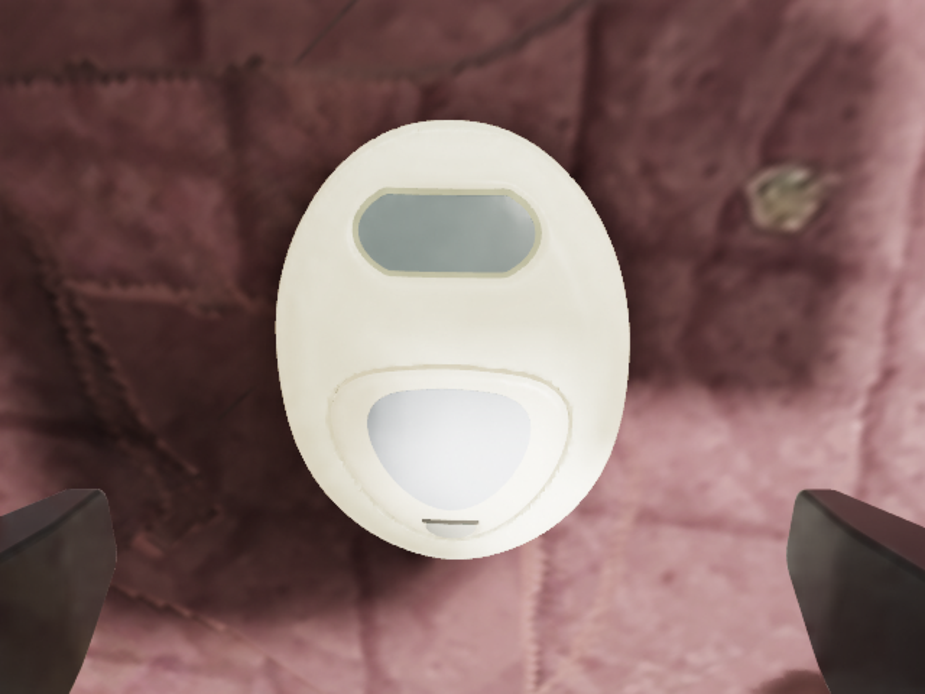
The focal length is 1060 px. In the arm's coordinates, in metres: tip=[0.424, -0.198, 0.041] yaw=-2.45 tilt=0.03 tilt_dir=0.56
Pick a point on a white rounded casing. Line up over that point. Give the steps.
White rounded casing: pixel (490, 467)
Where the gripper would land: (462, 357)
Error right in the picture ≈ 0.004 m
Error up in the picture ≈ -0.019 m
Picture right, in the arm's axes = (cos(yaw), sin(yaw)) = (cos(-2.45), sin(-2.45)) = (-0.770, -0.638)
Picture up, in the arm's axes = (-sin(yaw), cos(yaw)) = (0.638, -0.770)
Move = error right * picture right + error up * picture up = 0.004 * (-0.770, -0.638) + (-0.019) * (0.638, -0.770) = (-0.015, 0.012) m
Goal = tip + move = (0.424, -0.198) + (-0.015, 0.012) = (0.409, -0.186) m
Length of the move = sqrt((-0.015)^2 + 0.012^2) = 0.019 m
Lined up before the move (within 0.02 m)? 0.019 < 0.02, so yes
